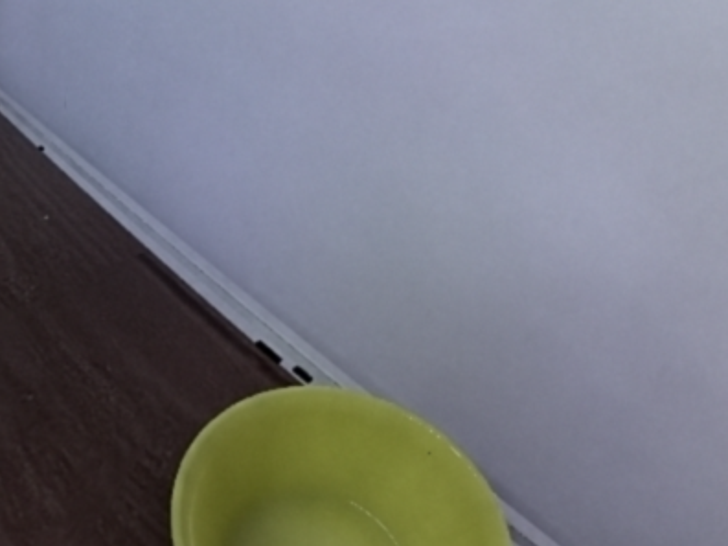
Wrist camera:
> From where this photo was taken, how far away is the spot at [307, 300]? In inches, please.
12.4 in
> Along the viewing direction, how far away is the spot at [420, 4]? In inches, please.
8.9 in
> Could you check if the yellow-green bowl at [361, 499] is closer to the camera than 10 in?
yes
> Between the spot at [554, 335] and the yellow-green bowl at [361, 499], how far is it? In inches, please.
4.6 in
> Quick one: the spot at [657, 322] or the spot at [188, 263], which is farther out from the camera?
the spot at [188, 263]
